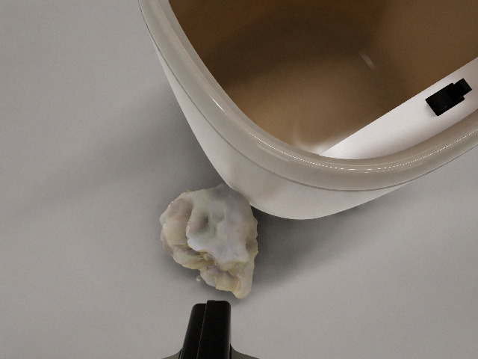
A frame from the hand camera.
Q: how far do I still have to push forward to be even with the surface at x=266, y=172
A: 0.016 m
Q: Should you shift left or right to be lined up with the surface at x=166, y=320?
1. left
2. right
A: 1.
Q: What two moves in the plane perpendicular to the gripper's axis would put the TCP in line with the surface at x=240, y=244?
A: Right: 0.008 m / up: 0.001 m
Q: The surface at x=266, y=172 — left of the gripper or not?
1. No
2. Yes
A: 1.
